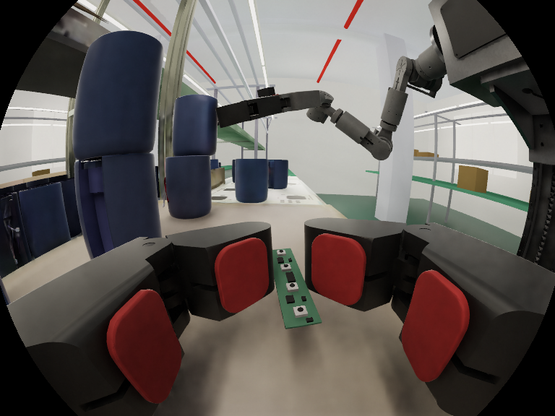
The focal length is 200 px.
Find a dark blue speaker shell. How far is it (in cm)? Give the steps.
Pixel: (254, 191)
Opposite edges: (235, 180), (268, 180)
Span in pixels = 268 − 235 = 33 px
True span ≈ 8.6 cm
Depth = focal length × true span / span in pixels = 200 × 8.6 / 33 = 52.1 cm
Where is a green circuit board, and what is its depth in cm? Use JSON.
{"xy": [297, 312], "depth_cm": 8.3}
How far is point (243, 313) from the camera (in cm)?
12.6
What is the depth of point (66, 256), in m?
0.148
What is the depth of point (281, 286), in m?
0.105
